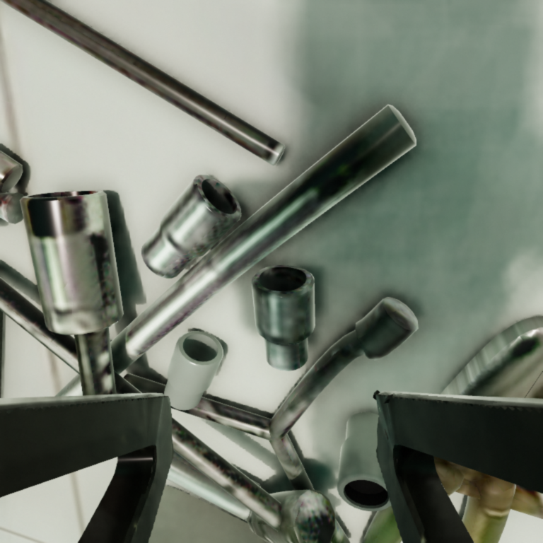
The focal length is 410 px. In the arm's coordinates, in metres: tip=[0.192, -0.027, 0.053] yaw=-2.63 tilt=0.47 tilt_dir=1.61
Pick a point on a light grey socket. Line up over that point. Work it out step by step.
Light grey socket: at (187, 370)
Going straight down, the gripper lands at: (322, 250)
Error right in the image ≈ -0.055 m
Error up in the image ≈ -0.054 m
Image right, in the arm's axes = (cos(yaw), sin(yaw)) = (cos(-2.63), sin(-2.63)) = (-0.872, -0.490)
Image up, in the arm's axes = (-sin(yaw), cos(yaw)) = (0.490, -0.872)
Move = error right · image right + error up · image up = -0.055 · (-0.872, -0.490) + (-0.054) · (0.490, -0.872) = (0.022, 0.074) m
New position = tip + move = (0.192, -0.027) + (0.022, 0.074) = (0.214, 0.047) m
Distance to move = √(0.022² + 0.074²) = 0.077 m
Lined up to begin with (within 0.02 m)? 0.077 ≥ 0.02, so no
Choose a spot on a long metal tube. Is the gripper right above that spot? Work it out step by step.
Long metal tube: at (310, 196)
Going straight down, the gripper lands at: (322, 250)
Error right in the image ≈ -0.004 m
Error up in the image ≈ 0.028 m
Image right, in the arm's axes = (cos(yaw), sin(yaw)) = (cos(-2.63), sin(-2.63)) = (-0.872, -0.490)
Image up, in the arm's axes = (-sin(yaw), cos(yaw)) = (0.490, -0.872)
Move = error right · image right + error up · image up = -0.004 · (-0.872, -0.490) + 0.028 · (0.490, -0.872) = (0.017, -0.022) m
New position = tip + move = (0.192, -0.027) + (0.017, -0.022) = (0.209, -0.049) m
Distance to move = √(0.017² + (-0.022)²) = 0.028 m
Lined up (within 0.02 m)? 0.028 ≥ 0.02, so no
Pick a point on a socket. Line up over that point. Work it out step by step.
Socket: at (294, 314)
Going straight down, the gripper lands at: (322, 250)
Error right in the image ≈ -0.007 m
Error up in the image ≈ -0.017 m
Image right, in the arm's axes = (cos(yaw), sin(yaw)) = (cos(-2.63), sin(-2.63)) = (-0.872, -0.490)
Image up, in the arm's axes = (-sin(yaw), cos(yaw)) = (0.490, -0.872)
Move = error right · image right + error up · image up = -0.007 · (-0.872, -0.490) + (-0.017) · (0.490, -0.872) = (-0.002, 0.018) m
New position = tip + move = (0.192, -0.027) + (-0.002, 0.018) = (0.190, -0.009) m
Distance to move = √((-0.002)² + 0.018²) = 0.018 m
Lined up to begin with (within 0.02 m)? 0.018 < 0.02, so yes
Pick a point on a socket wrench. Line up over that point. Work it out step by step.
Socket wrench: at (392, 317)
Going straight down, the gripper lands at: (322, 250)
Error right in the image ≈ 0.028 m
Error up in the image ≈ -0.017 m
Image right, in the arm's axes = (cos(yaw), sin(yaw)) = (cos(-2.63), sin(-2.63)) = (-0.872, -0.490)
Image up, in the arm's axes = (-sin(yaw), cos(yaw)) = (0.490, -0.872)
Move = error right · image right + error up · image up = 0.028 · (-0.872, -0.490) + (-0.017) · (0.490, -0.872) = (-0.033, 0.001) m
New position = tip + move = (0.192, -0.027) + (-0.033, 0.001) = (0.159, -0.026) m
Distance to move = √((-0.033)² + 0.001²) = 0.033 m
Lined up to begin with (within 0.02 m)? 0.033 ≥ 0.02, so no
